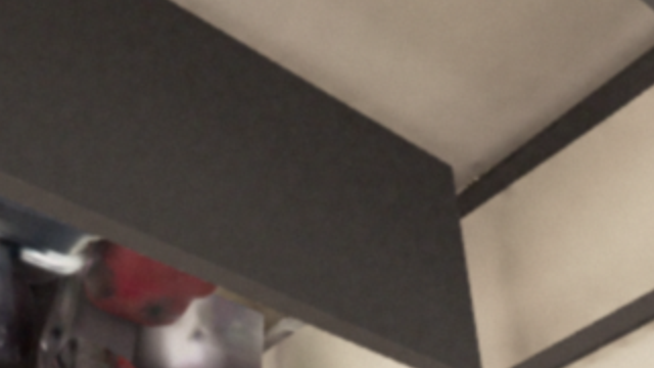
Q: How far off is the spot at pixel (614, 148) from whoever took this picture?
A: Close to 98.7 centimeters.
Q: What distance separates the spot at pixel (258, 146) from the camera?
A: The camera is 85.2 centimeters from the spot at pixel (258, 146).
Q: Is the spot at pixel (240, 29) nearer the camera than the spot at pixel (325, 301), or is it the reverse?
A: Looks like the spot at pixel (325, 301).
